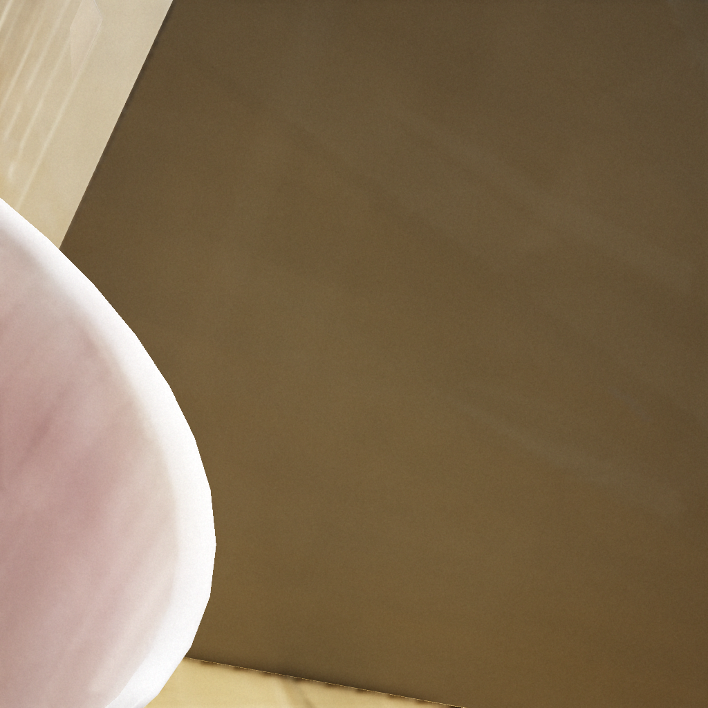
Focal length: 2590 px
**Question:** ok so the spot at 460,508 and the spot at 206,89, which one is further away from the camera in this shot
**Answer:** The spot at 460,508.

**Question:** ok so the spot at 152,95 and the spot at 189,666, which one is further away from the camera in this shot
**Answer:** The spot at 189,666.

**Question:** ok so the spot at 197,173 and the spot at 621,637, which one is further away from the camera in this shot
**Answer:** The spot at 621,637.

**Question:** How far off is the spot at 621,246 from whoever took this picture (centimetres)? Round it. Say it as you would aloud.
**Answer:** Fifty-three centimetres.

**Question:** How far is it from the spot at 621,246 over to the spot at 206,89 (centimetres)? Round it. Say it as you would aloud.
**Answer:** Ten centimetres.

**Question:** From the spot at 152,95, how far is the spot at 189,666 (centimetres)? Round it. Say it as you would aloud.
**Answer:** Fourteen centimetres.

